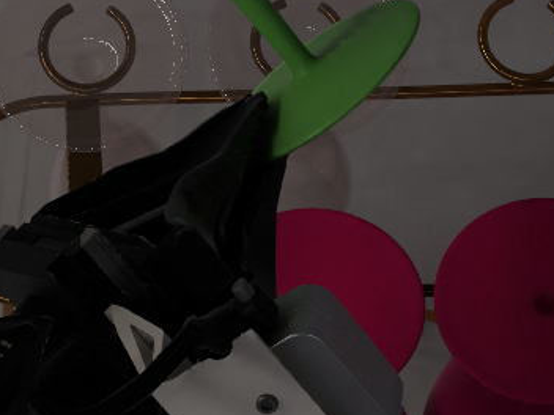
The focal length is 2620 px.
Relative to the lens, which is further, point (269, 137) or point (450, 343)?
point (450, 343)

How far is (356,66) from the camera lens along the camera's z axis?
0.78 metres

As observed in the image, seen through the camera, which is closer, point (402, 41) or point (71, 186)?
point (402, 41)

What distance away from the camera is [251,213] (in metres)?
0.76

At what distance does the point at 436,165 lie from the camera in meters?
1.27

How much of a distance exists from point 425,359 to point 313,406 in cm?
59.3

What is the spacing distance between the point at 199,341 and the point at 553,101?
26.68 inches

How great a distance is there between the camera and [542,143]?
127.6 centimetres

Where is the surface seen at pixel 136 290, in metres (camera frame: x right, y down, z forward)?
(-0.037, 0.022, 0.690)

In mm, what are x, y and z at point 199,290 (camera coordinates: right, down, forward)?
(-21, 22, 692)

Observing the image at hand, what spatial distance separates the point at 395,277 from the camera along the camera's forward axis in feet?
2.90

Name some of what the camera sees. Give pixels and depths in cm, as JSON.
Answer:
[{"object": "pink wine glass", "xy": [528, 400], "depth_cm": 86.4}, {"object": "green wine glass", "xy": [348, 68], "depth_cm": 78.3}, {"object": "gold wine glass rack", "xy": [471, 90], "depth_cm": 92.5}]

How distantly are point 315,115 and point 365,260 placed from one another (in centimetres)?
12.4

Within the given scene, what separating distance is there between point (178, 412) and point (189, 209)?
3.54 inches

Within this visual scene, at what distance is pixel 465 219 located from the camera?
1.26m

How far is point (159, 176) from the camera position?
789 millimetres

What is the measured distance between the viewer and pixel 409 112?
4.202ft
